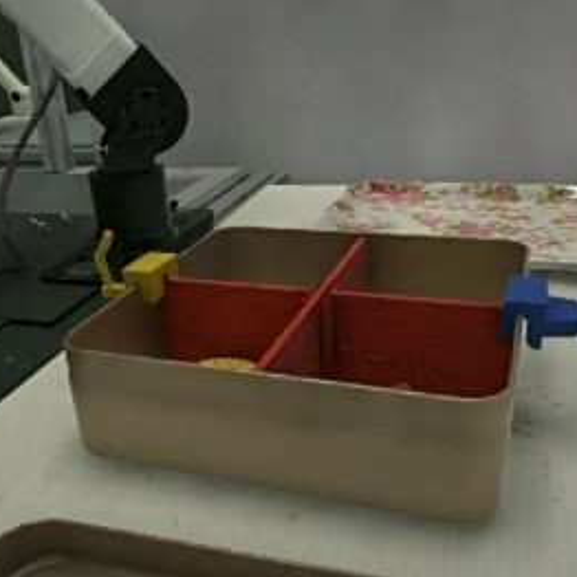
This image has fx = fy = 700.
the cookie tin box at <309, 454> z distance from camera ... 263 mm
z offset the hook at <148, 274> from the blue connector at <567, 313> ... 50 mm
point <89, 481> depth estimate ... 287 mm
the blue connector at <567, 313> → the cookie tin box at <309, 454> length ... 128 mm
